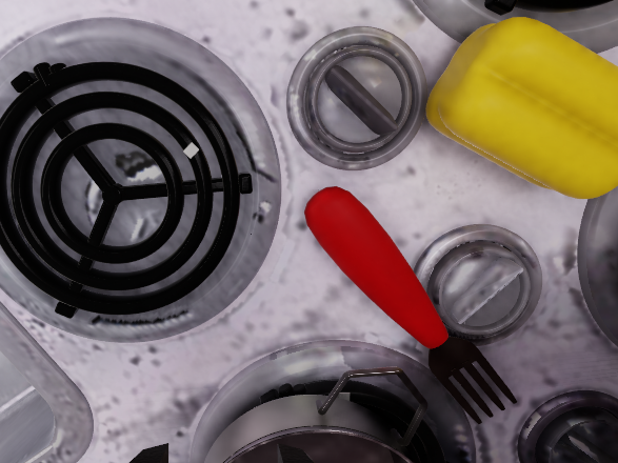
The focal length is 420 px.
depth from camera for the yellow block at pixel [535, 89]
The camera is 148 millimeters from the yellow block at pixel [535, 89].

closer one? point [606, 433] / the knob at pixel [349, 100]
the knob at pixel [349, 100]

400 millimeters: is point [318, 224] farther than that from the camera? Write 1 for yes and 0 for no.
0

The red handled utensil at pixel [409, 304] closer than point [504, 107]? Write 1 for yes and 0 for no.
0

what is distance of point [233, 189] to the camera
161 millimeters or so.

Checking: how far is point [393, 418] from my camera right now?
210 millimeters from the camera.

